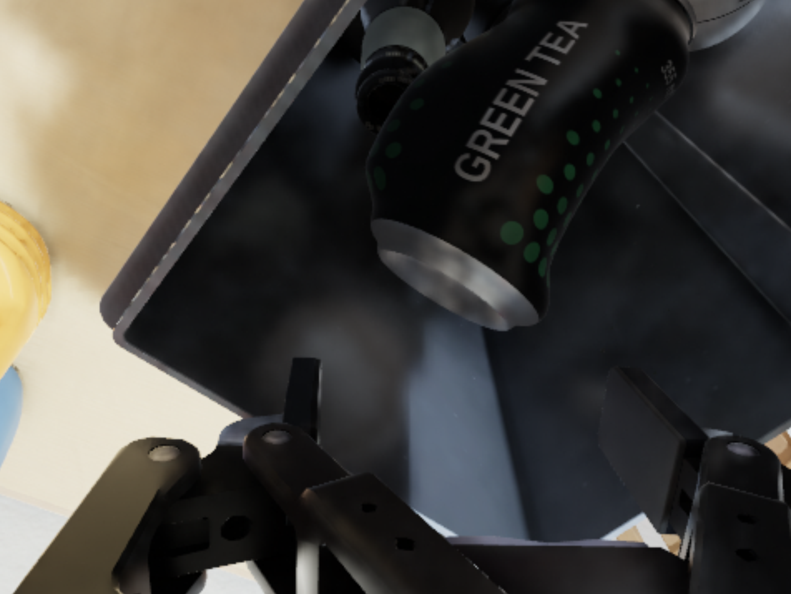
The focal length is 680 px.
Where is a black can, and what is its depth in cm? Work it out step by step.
Location: (549, 84)
Endpoints: (427, 67), (601, 169)
Apparent span = √((601 - 427)² + (169 - 67)²) = 202 px
Actual span ≈ 6.1 cm
Depth = focal length · actual span / apparent span = 680 · 6.1 / 202 = 20.5 cm
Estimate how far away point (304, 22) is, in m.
0.124
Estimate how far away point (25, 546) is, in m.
0.711
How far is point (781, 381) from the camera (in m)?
0.166
